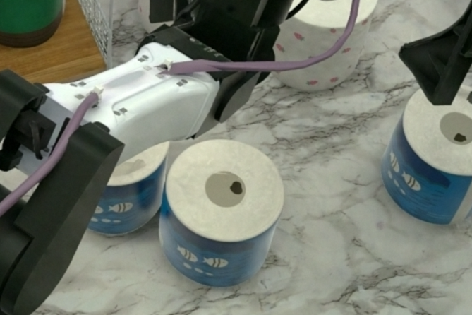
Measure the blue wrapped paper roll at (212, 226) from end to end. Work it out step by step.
Actual size ≈ 14.5 cm
Edge pixels: (194, 281), (241, 142)
Size in pixels = √((241 − 194)² + (281 − 142)²) = 147 px
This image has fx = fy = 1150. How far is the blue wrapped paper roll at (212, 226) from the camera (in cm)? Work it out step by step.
Depth = focal length × actual size / size in pixels = 1150 × 14.5 / 147 = 113.4 cm
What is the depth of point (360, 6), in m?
1.201
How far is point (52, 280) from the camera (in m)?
0.720
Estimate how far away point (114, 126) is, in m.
0.717
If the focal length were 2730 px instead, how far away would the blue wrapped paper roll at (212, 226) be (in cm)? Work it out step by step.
Depth = focal length × actual size / size in pixels = 2730 × 14.5 / 147 = 269.3 cm
